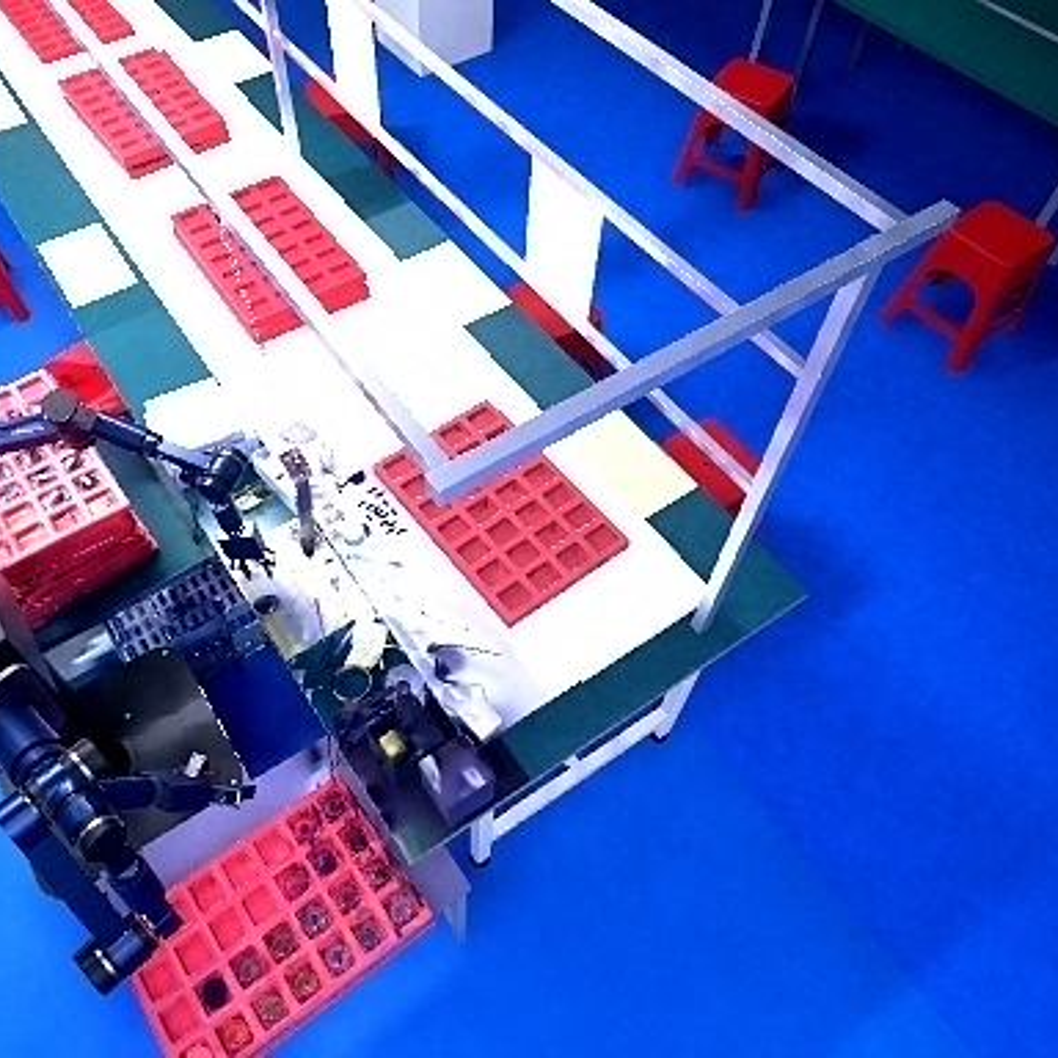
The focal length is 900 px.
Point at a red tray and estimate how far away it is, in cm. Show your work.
Location: (241, 902)
Opposite edges: (215, 860), (316, 1008)
Apparent size = √((316 - 215)² + (1008 - 860)²) = 179 px
Actual size ≈ 35.0 cm
Depth = focal length · actual size / apparent size = 900 · 35.0 / 179 = 176.0 cm
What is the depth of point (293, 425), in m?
2.274
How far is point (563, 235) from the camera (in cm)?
176.3
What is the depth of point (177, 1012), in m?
1.704
